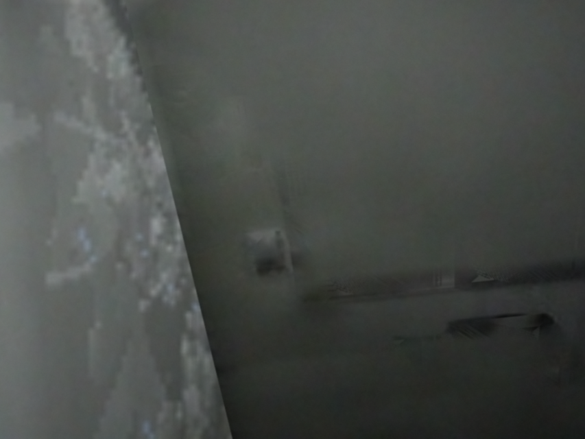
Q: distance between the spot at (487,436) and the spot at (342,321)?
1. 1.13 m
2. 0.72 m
2
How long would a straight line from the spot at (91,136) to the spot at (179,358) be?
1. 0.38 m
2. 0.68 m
2
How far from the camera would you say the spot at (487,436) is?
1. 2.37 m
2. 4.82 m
1
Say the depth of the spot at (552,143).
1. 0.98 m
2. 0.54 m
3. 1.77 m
3
